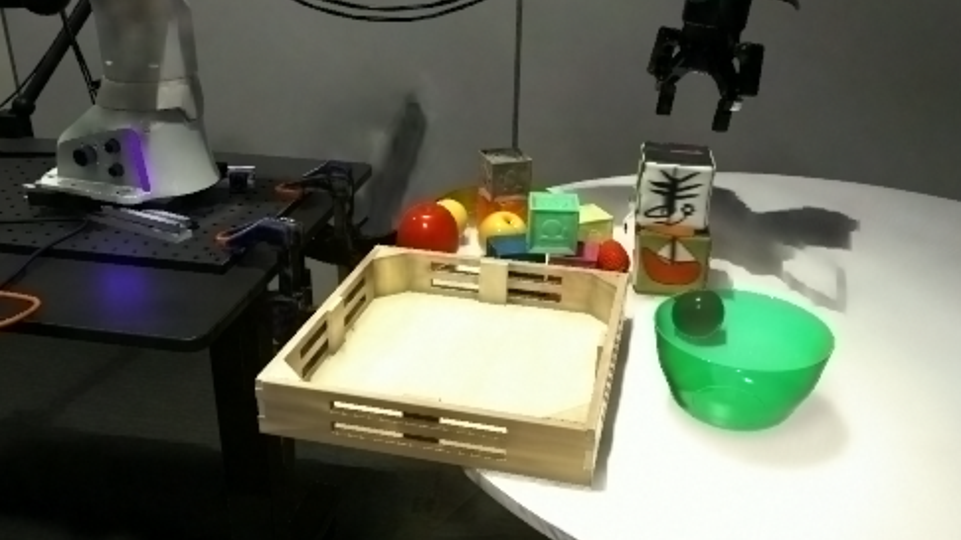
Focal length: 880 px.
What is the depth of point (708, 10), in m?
0.997
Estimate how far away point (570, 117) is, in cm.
198.3
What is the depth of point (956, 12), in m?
1.768
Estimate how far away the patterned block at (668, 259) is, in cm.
96.0
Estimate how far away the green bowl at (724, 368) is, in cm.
70.4
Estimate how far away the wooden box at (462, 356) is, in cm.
79.6
